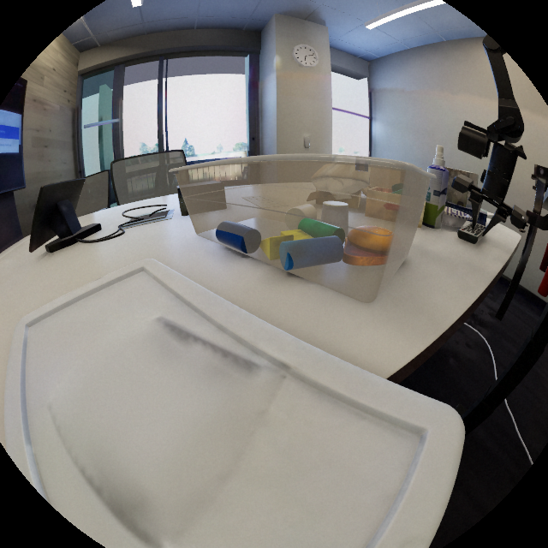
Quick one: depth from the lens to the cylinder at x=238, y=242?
25.1 cm
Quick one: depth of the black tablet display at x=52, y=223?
36.8 cm
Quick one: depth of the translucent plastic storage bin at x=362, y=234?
14.0 cm
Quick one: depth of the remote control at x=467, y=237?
32.1 cm
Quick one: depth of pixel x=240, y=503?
5.1 cm
